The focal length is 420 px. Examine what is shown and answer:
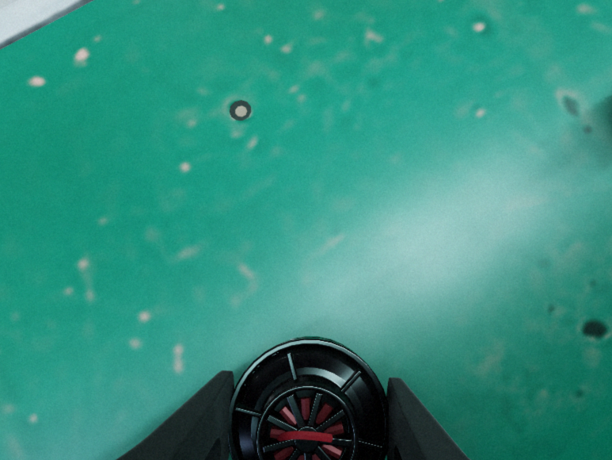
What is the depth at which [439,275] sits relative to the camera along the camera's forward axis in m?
0.146

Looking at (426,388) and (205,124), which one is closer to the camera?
(426,388)

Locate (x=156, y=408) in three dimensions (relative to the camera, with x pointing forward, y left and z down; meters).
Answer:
(0.142, 0.050, 0.060)

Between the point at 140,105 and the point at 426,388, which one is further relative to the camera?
the point at 140,105

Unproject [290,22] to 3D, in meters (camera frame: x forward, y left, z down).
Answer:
(0.167, 0.006, -0.083)

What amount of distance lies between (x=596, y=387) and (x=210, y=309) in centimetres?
13.4

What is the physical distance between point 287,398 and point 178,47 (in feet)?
0.466

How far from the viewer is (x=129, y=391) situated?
0.470 feet

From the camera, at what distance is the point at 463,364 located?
140 millimetres

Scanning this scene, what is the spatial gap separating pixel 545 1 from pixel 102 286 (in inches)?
7.96

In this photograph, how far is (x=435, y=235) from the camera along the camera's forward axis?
0.487 ft

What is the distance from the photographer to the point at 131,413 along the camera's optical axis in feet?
0.466

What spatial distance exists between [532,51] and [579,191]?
2.28 inches

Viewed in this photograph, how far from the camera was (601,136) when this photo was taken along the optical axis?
0.153 metres

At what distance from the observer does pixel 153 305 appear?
14.8 centimetres

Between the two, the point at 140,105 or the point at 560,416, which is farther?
the point at 140,105

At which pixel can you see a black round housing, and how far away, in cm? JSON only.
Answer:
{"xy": [313, 425], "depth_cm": 8.7}

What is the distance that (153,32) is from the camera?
169 millimetres
